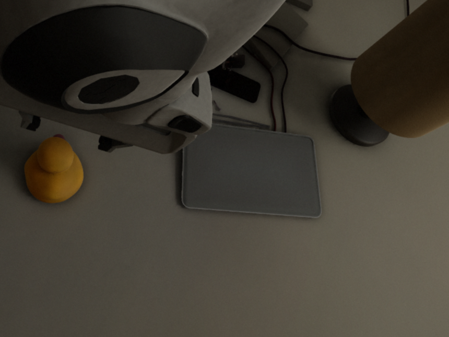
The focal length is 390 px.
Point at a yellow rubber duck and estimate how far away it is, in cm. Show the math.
Location: (59, 178)
Endpoints: (28, 187), (77, 155)
Span in the image = sqrt((77 - 28)**2 + (187 - 155)**2) = 59 px
Real span ~ 6.8 cm
Distance = focal length * real span / span in the image = 390 * 6.8 / 59 = 44.9 cm
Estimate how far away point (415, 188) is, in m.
0.642
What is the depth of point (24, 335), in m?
0.420
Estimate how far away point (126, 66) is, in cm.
18.4
